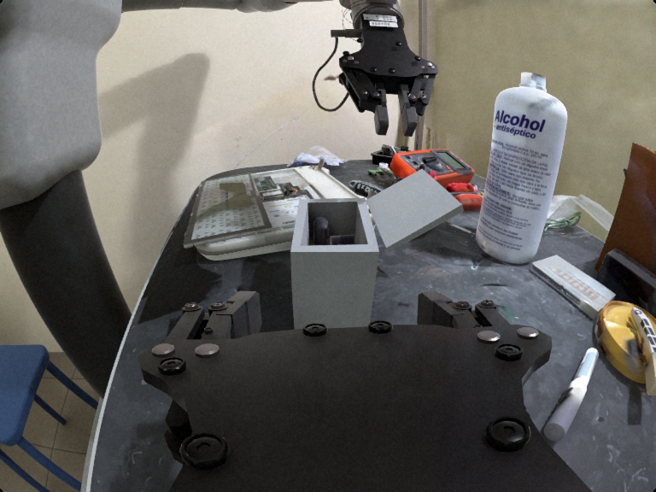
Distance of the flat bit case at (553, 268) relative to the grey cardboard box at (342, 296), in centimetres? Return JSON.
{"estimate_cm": 25.6}
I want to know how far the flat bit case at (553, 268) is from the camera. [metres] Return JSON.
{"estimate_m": 0.246}
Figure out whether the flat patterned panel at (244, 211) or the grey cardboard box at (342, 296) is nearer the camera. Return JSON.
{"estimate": "grey cardboard box"}
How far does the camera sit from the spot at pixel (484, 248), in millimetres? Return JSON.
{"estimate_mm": 295}
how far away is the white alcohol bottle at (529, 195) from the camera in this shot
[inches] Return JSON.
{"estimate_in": 9.2}
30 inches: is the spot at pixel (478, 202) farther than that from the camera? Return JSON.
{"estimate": false}
